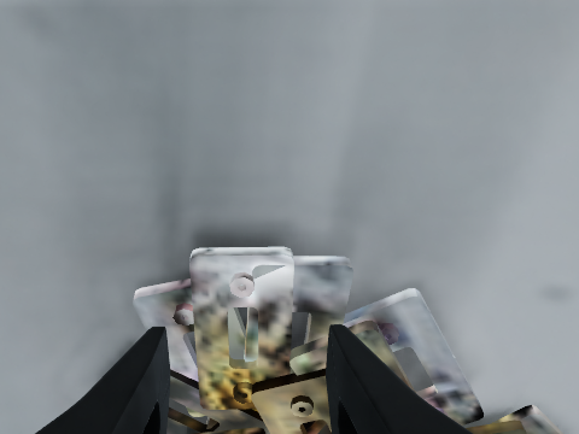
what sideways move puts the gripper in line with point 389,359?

right 3.3 centimetres

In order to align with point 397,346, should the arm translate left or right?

right

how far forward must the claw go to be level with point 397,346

1.8 centimetres

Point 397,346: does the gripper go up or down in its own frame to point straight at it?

down

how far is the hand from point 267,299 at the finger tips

1.4 centimetres

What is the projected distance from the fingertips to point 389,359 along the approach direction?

1.0 centimetres

